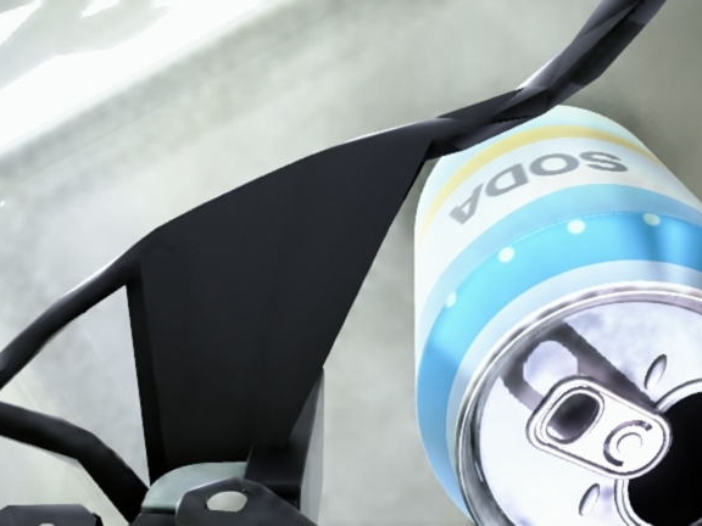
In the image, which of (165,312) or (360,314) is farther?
(360,314)

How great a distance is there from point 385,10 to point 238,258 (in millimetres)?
133

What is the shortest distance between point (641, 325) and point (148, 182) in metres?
0.158

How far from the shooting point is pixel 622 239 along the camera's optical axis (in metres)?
0.158

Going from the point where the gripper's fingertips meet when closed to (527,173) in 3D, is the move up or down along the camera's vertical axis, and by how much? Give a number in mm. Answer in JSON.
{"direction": "up", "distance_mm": 39}

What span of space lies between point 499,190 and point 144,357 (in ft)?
0.268

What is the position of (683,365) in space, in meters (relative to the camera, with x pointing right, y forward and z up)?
(0.050, 0.155, -0.016)

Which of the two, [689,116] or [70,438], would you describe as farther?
[689,116]

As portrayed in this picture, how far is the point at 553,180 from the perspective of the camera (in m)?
0.185

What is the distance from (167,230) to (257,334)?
2.1 centimetres

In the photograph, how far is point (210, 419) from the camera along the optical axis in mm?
136

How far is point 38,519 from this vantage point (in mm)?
110

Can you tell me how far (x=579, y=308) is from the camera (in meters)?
0.154

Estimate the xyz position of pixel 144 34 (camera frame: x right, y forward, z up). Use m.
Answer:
(-0.037, 0.183, 0.040)

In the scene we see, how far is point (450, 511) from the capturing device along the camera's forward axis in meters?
0.300

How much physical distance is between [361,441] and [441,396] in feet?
0.435

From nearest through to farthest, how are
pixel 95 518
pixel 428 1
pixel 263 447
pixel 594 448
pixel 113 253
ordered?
pixel 95 518 < pixel 263 447 < pixel 594 448 < pixel 428 1 < pixel 113 253

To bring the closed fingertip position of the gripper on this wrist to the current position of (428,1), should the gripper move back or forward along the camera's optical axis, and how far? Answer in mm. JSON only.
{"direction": "forward", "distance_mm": 85}

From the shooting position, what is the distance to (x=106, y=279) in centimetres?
14.2

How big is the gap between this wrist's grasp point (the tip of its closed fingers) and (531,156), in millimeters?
56

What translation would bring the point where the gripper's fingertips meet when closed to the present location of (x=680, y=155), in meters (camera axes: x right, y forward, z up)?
(0.046, 0.094, 0.049)

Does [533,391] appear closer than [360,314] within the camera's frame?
Yes

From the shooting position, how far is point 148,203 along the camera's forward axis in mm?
276

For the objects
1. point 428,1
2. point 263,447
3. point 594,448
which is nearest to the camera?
point 263,447

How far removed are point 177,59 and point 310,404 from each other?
13.0 centimetres

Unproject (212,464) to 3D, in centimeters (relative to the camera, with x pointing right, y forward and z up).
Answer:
(-1.8, 13.1, -2.6)

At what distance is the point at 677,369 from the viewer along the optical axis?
0.155m
